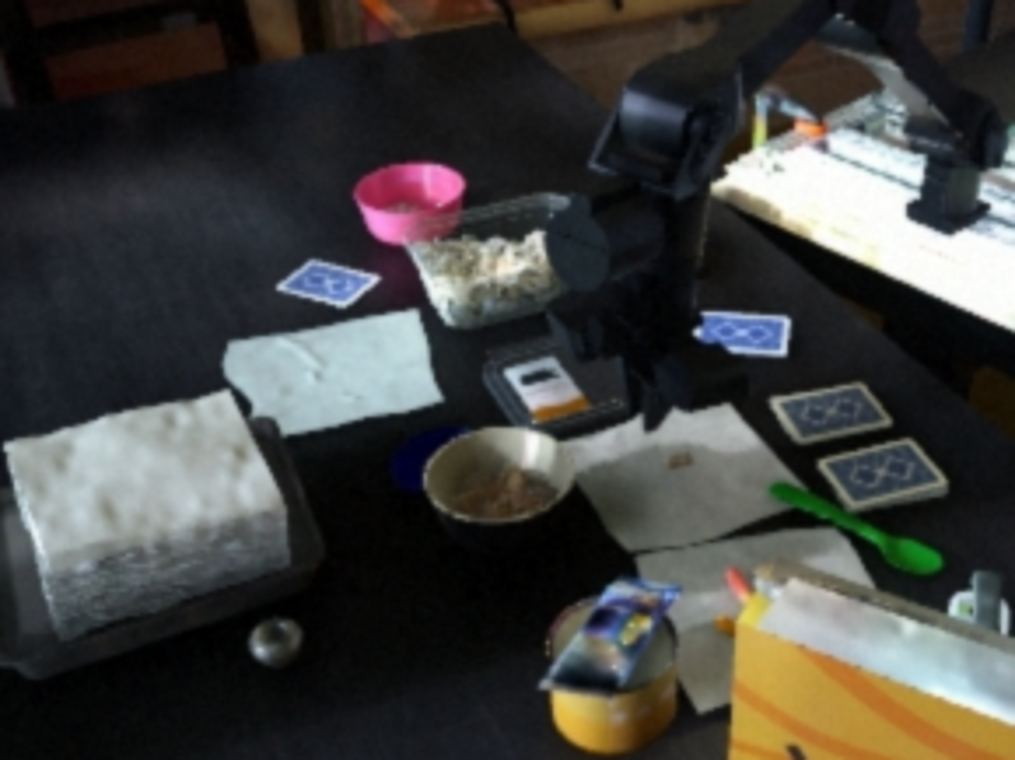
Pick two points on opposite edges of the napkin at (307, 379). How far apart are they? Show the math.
Physical size ≈ 17.3 cm
Endpoints: (241, 391), (430, 357)
Apparent size = √((430 − 241)² + (391 − 357)²) = 192 px
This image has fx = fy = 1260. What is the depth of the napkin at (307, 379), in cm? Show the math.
Depth = focal length × physical size / apparent size = 1260 × 17.3 / 192 = 113.5 cm
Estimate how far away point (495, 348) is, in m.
1.198
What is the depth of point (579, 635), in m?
0.799
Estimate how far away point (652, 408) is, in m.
0.966
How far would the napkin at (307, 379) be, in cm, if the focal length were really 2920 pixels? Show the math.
Depth = focal length × physical size / apparent size = 2920 × 17.3 / 192 = 263.1 cm
